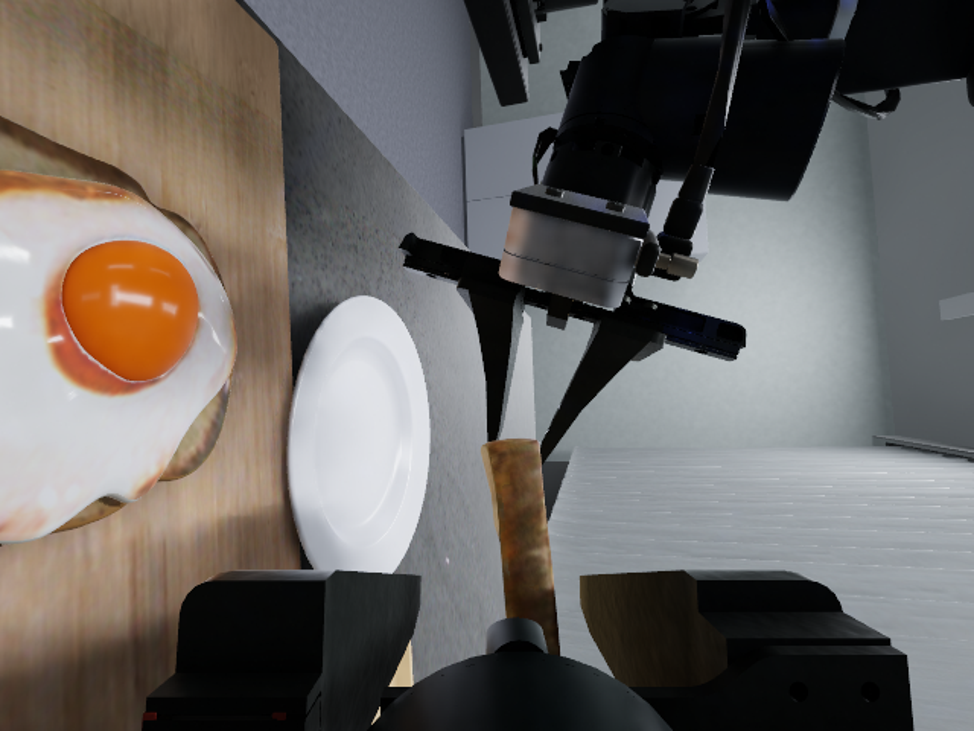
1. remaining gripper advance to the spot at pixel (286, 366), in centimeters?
6.3 centimetres
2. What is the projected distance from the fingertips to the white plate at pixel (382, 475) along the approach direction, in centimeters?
19.8 centimetres
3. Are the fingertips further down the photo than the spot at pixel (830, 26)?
yes
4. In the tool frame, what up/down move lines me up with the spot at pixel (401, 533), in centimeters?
down: 3.3 centimetres
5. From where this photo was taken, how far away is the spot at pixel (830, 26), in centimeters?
22.6 centimetres
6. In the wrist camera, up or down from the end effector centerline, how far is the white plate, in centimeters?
up: 1.1 centimetres
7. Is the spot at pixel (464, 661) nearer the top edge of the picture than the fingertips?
no
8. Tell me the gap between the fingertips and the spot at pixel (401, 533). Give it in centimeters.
21.2 centimetres
